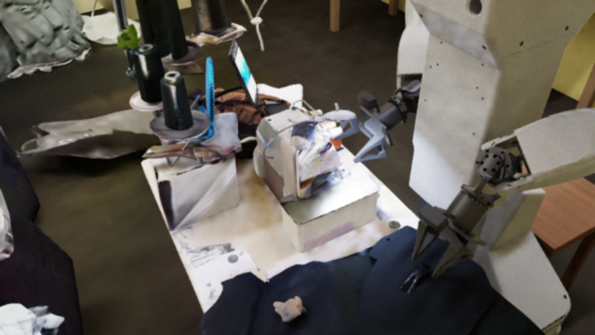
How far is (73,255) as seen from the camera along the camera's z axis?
1.93 metres

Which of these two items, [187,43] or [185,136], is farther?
[187,43]

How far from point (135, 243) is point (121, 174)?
1.661 feet

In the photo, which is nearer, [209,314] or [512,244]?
[209,314]

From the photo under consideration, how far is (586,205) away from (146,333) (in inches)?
60.19

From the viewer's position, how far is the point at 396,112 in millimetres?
1056

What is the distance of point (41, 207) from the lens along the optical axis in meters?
2.16

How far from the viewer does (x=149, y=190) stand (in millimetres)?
2215

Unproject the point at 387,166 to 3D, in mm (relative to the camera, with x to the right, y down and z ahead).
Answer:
(451, -6, 2267)

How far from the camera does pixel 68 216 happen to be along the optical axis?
2.10 m

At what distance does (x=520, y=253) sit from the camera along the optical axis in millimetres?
1276

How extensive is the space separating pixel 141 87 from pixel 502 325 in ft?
2.64

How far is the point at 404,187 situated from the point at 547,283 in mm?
933

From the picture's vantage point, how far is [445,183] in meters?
0.97

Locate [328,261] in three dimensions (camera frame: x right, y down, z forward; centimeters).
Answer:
(6.3, 18.9, 90.9)

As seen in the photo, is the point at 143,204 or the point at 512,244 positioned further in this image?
the point at 143,204

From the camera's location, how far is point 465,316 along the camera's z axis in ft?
2.56
